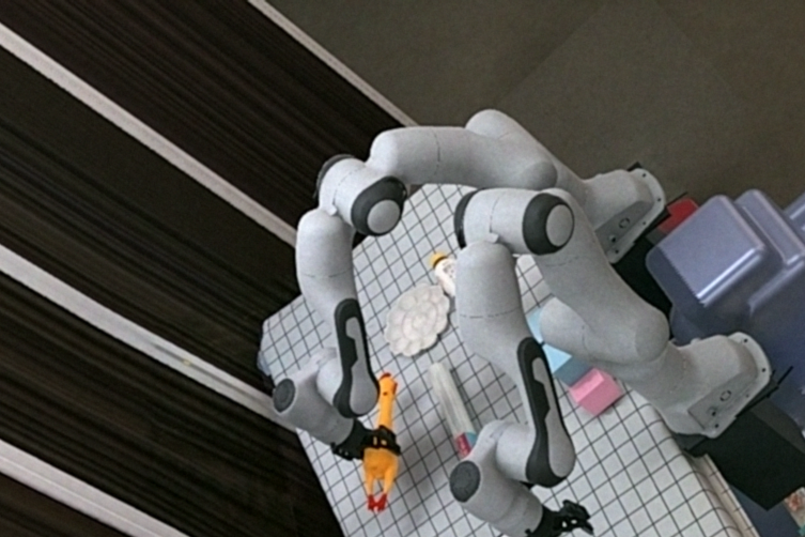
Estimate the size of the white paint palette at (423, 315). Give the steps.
Physical size ≈ 17.0 cm
Opposite edges: (384, 336), (448, 302)
Apparent size = √((448 − 384)² + (336 − 302)²) = 72 px
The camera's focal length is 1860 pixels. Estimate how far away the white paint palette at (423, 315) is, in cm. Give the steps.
Depth = focal length × physical size ÷ apparent size = 1860 × 17.0 ÷ 72 = 439.2 cm
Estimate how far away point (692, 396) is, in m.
3.44
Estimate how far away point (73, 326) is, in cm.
414.2
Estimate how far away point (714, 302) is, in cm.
359.4
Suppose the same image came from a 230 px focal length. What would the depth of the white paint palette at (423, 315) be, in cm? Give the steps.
Depth = focal length × physical size ÷ apparent size = 230 × 17.0 ÷ 72 = 54.3 cm
